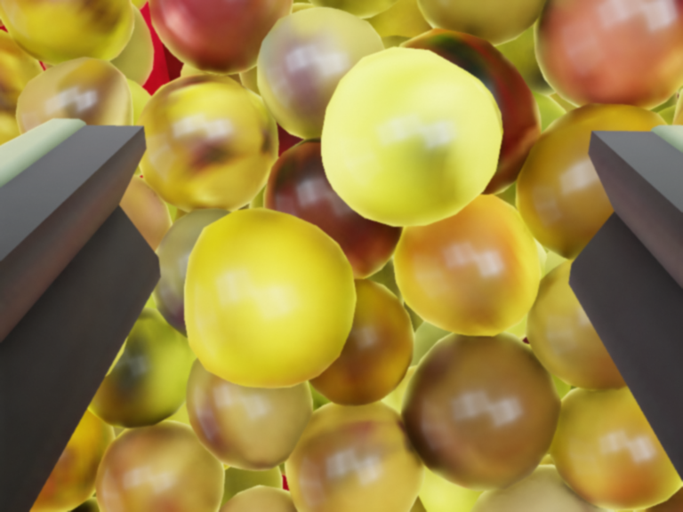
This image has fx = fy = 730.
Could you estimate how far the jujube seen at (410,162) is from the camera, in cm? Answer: 12.7 cm
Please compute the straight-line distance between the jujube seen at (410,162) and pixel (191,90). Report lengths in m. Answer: 0.069 m
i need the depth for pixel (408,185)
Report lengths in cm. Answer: 12.9 cm
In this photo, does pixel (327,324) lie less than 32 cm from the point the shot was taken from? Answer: Yep
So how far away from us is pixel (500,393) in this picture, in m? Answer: 0.160 m
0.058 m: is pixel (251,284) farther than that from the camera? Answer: Yep
